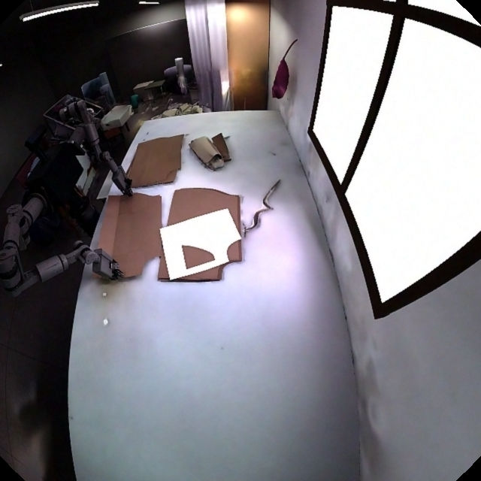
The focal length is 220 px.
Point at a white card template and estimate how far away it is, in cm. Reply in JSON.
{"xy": [204, 234], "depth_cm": 107.5}
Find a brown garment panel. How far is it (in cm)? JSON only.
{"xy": [137, 231], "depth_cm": 110.4}
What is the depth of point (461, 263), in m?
0.264
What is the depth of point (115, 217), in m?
1.150
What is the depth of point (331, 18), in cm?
51.7
